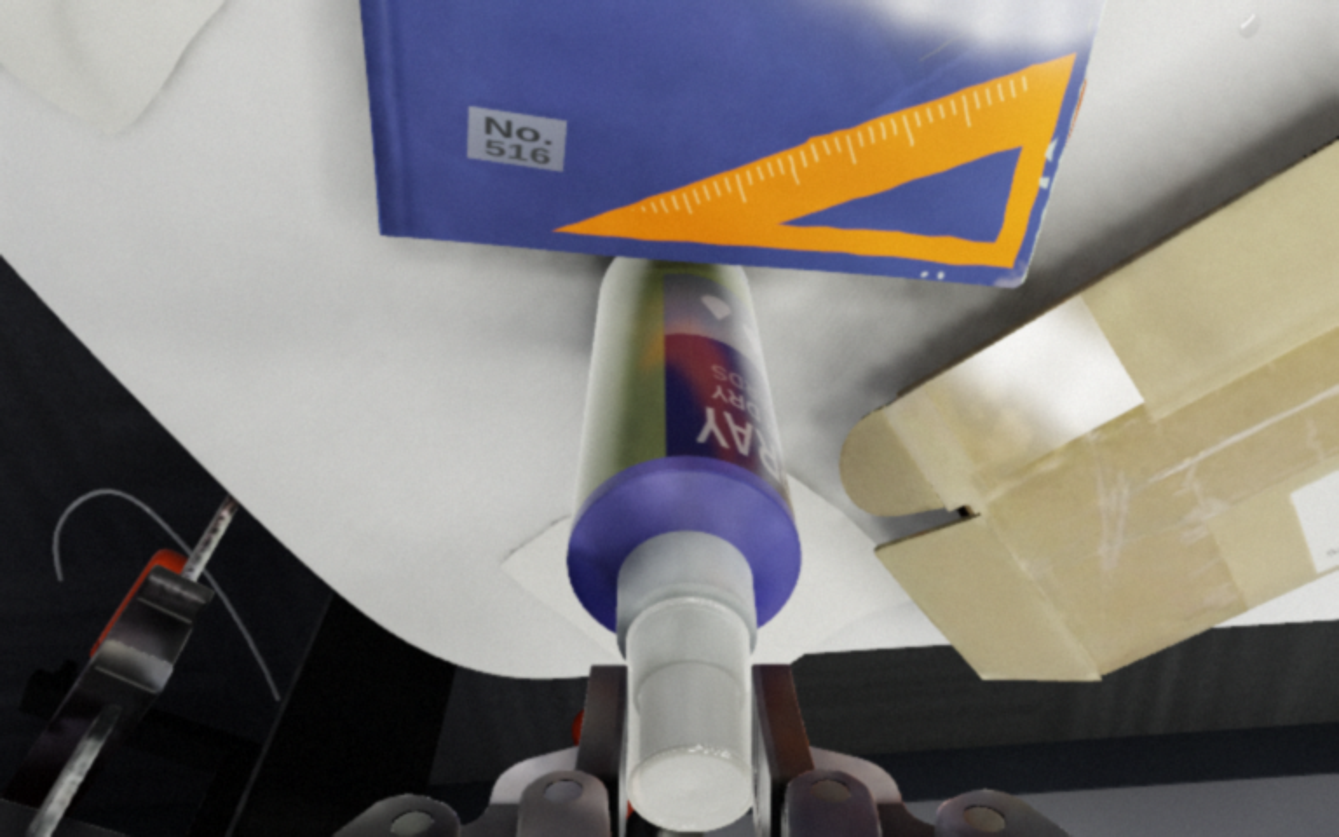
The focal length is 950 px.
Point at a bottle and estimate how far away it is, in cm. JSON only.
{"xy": [651, 532], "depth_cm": 19.5}
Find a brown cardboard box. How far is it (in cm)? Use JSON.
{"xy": [1214, 466], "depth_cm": 28.4}
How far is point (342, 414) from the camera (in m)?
0.344
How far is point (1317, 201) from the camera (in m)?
0.244
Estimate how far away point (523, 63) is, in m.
0.241
